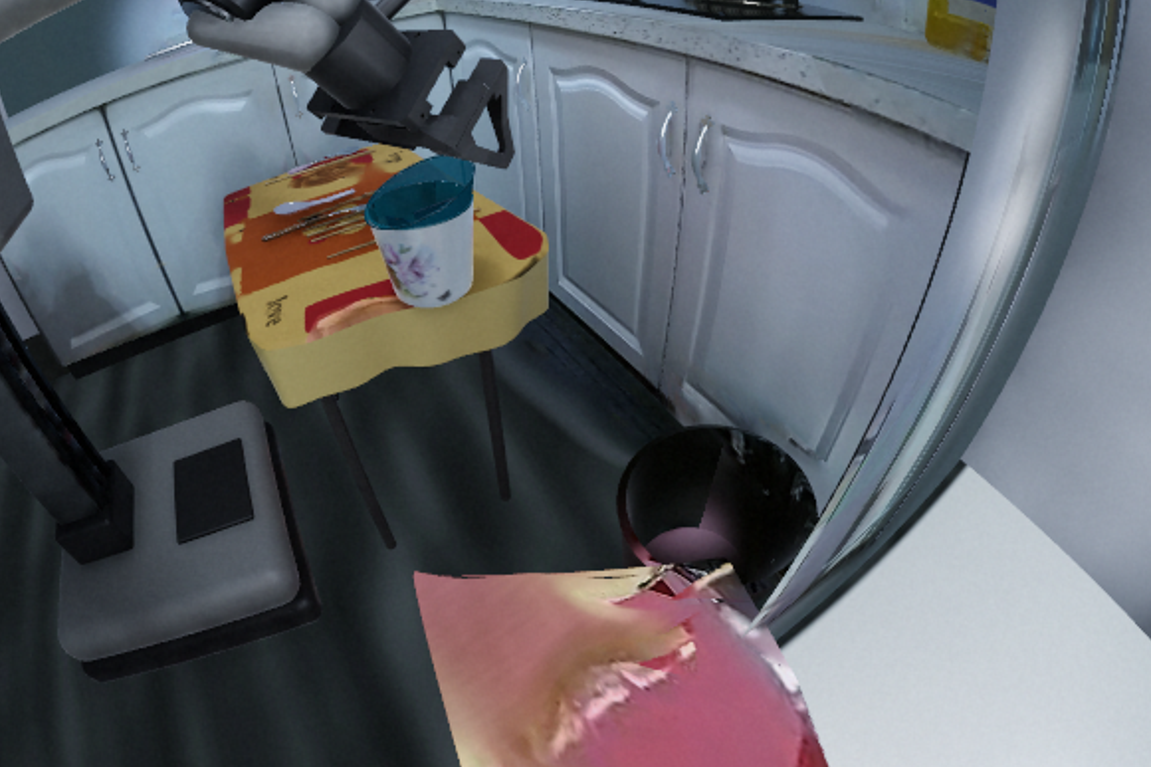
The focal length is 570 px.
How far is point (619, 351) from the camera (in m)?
1.17
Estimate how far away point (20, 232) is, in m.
1.14
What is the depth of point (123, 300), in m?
1.38
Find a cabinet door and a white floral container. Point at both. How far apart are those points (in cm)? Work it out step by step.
Cabinet door: pixel (78, 232), depth ≈ 122.0 cm
White floral container: pixel (420, 252), depth ≈ 57.7 cm
Offset in the image plane ≈ 104.9 cm
Depth offset = 122.0 - 57.7 = 64.3 cm
Distance = √(offset in the image plane² + depth offset²) = √(104.9² + 64.3²) = 123.0 cm
